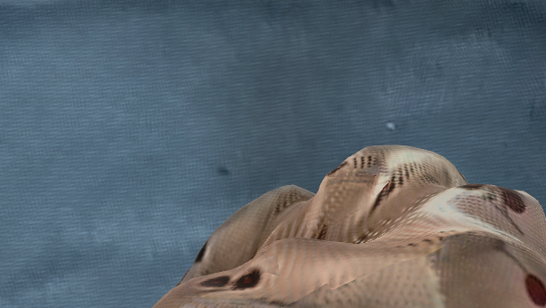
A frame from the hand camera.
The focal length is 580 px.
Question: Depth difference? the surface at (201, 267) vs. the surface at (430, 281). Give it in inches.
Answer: around 1.9 inches

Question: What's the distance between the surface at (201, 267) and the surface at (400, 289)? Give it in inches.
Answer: around 2.1 inches

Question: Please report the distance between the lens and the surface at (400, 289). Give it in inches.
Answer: around 2.5 inches

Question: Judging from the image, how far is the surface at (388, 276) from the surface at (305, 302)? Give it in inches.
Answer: around 0.4 inches

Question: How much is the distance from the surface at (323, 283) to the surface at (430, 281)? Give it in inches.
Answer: around 0.5 inches

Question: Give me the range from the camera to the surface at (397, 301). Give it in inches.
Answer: around 2.5 inches

